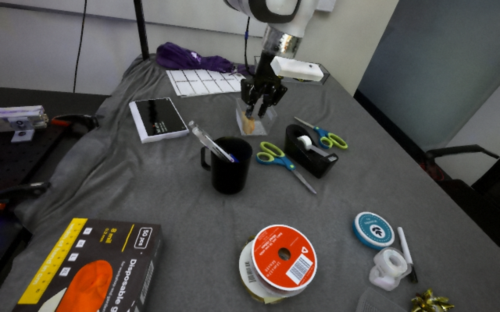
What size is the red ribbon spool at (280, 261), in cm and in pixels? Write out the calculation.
True span ≈ 10.2 cm
Endpoints: (258, 283), (305, 237)
Apparent span = √((305 - 258)² + (283 - 237)²) = 66 px
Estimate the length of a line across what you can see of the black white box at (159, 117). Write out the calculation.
True span ≈ 12.1 cm
Endpoints: (135, 123), (179, 114)
Apparent span = √((179 - 135)² + (123 - 114)²) = 45 px
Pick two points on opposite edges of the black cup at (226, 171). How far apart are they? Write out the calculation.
True span ≈ 12.3 cm
Endpoints: (226, 136), (226, 194)
Apparent span = 194 - 136 = 58 px
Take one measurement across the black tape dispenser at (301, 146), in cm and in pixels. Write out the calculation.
True span ≈ 14.6 cm
Endpoints: (285, 133), (330, 169)
Apparent span = √((330 - 285)² + (169 - 133)²) = 58 px
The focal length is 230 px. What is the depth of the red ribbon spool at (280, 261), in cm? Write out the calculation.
Depth = focal length × true span / apparent span = 230 × 10.2 / 66 = 35.5 cm
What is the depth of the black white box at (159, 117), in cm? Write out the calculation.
Depth = focal length × true span / apparent span = 230 × 12.1 / 45 = 61.8 cm
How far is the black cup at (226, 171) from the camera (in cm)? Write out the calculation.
Depth = focal length × true span / apparent span = 230 × 12.3 / 58 = 48.8 cm
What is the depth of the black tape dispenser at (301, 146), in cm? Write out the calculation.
Depth = focal length × true span / apparent span = 230 × 14.6 / 58 = 57.9 cm
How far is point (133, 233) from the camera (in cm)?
34.5
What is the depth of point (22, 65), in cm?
101.9
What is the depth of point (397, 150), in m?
0.740
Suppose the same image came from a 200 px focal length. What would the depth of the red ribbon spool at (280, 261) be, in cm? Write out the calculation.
Depth = focal length × true span / apparent span = 200 × 10.2 / 66 = 30.9 cm
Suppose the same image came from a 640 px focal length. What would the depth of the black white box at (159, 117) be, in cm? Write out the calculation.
Depth = focal length × true span / apparent span = 640 × 12.1 / 45 = 172.1 cm
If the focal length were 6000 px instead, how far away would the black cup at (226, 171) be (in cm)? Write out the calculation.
Depth = focal length × true span / apparent span = 6000 × 12.3 / 58 = 1272.4 cm
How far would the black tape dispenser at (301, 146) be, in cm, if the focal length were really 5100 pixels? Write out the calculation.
Depth = focal length × true span / apparent span = 5100 × 14.6 / 58 = 1283.8 cm
